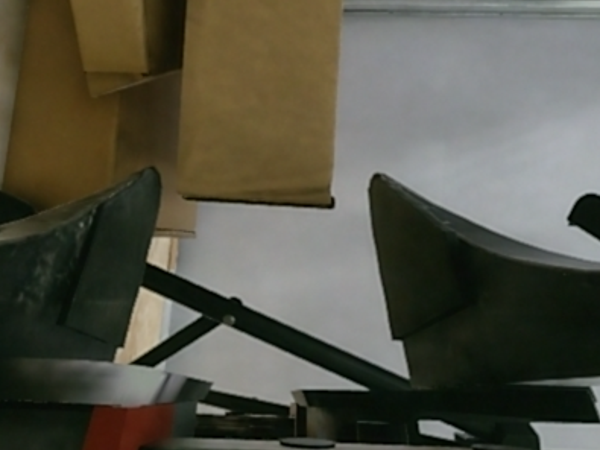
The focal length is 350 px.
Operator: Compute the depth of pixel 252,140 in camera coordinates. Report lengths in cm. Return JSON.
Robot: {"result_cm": 13.3}
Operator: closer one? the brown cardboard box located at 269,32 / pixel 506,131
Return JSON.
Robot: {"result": "brown cardboard box located at 269,32"}
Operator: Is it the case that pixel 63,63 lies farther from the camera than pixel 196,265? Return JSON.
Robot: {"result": false}
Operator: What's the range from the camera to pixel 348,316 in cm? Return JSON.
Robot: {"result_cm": 49.6}
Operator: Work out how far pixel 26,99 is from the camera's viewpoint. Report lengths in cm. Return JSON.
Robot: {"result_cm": 17.4}
